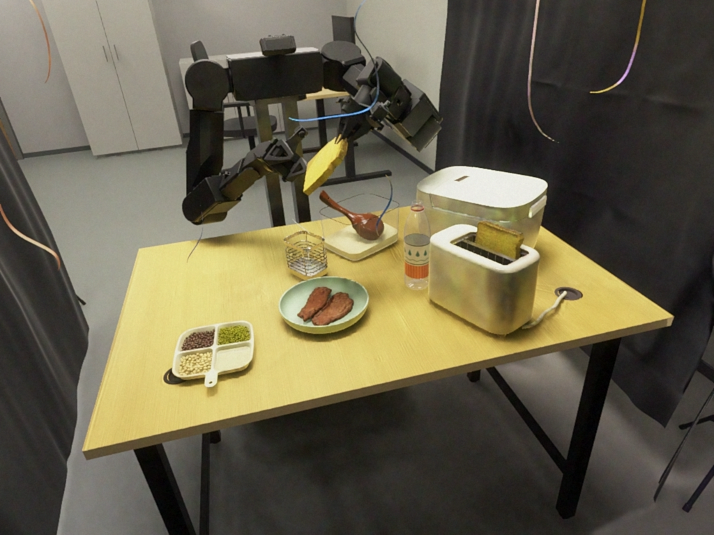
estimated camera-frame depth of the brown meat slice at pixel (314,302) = 114 centimeters
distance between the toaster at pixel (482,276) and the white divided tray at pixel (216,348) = 57 centimeters
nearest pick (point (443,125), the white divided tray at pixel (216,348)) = The white divided tray at pixel (216,348)
